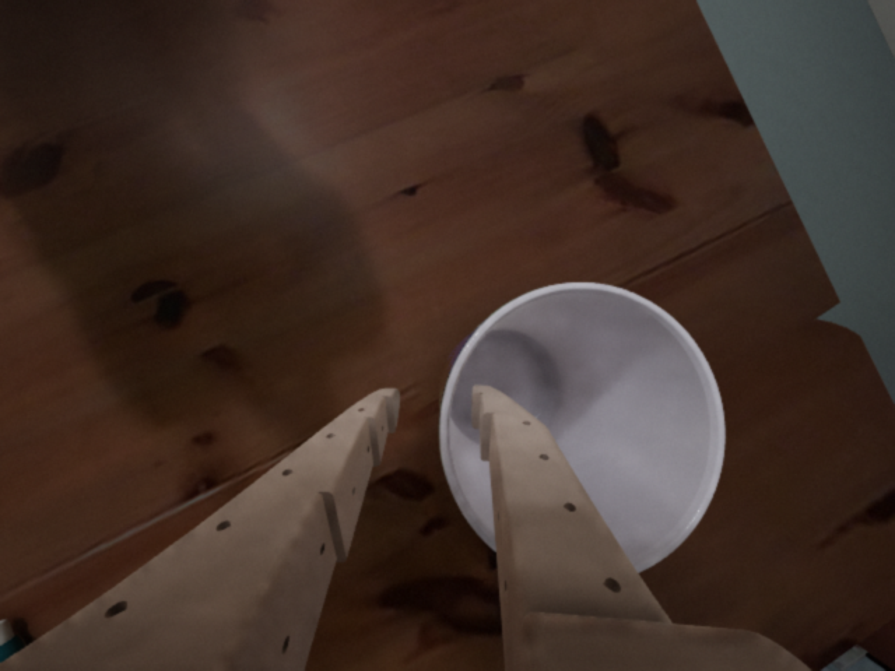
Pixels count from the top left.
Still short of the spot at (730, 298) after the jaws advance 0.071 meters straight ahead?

yes

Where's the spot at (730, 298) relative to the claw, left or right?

right

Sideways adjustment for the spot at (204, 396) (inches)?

5.6 inches left

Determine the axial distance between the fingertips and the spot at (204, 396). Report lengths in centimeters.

6.7 centimeters

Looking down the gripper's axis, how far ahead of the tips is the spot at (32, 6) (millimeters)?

154 millimeters

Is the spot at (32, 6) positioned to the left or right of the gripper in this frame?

left

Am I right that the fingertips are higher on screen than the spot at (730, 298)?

no

